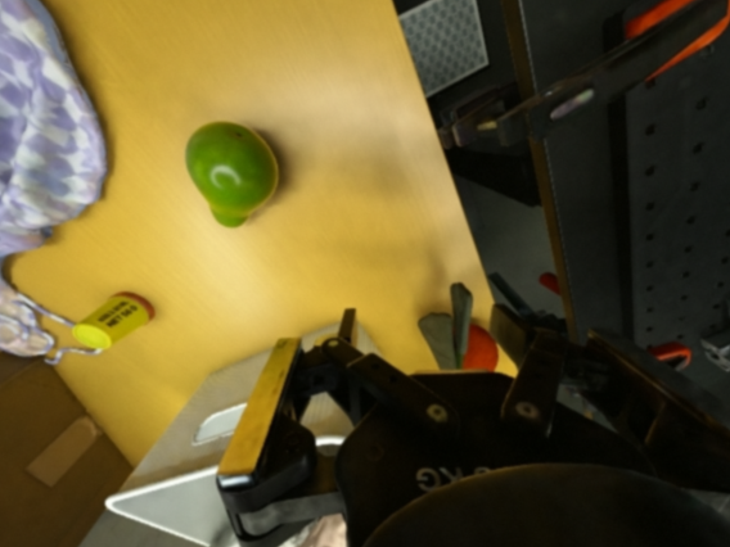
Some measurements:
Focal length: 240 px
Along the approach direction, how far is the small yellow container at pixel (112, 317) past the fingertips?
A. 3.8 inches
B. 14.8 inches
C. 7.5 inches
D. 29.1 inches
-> A
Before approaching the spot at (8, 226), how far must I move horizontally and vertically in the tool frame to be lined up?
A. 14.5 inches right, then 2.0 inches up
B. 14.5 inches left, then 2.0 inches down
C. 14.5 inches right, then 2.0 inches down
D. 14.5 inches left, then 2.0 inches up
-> D
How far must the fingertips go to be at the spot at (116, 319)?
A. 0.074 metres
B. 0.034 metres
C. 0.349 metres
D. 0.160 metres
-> C
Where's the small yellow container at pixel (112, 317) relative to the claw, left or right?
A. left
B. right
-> A
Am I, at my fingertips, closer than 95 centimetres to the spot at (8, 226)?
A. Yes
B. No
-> A
